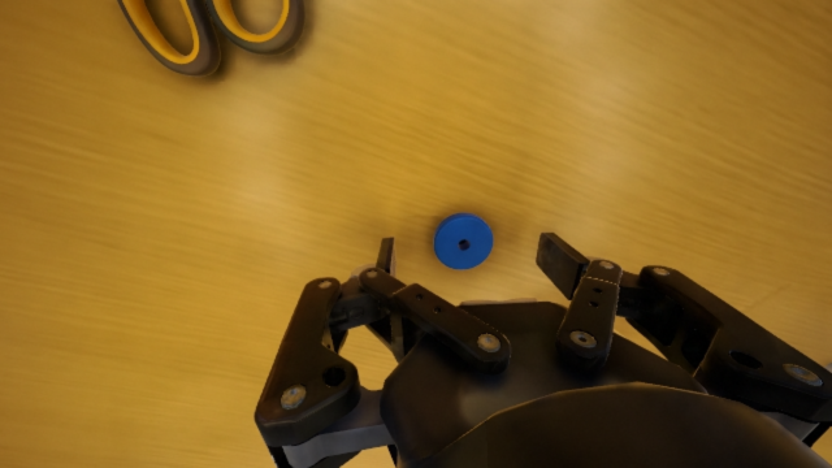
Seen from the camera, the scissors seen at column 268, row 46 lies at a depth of 4.7 inches.
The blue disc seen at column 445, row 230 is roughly 1.5 inches across.
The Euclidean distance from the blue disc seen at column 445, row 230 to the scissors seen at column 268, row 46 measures 5.0 inches.
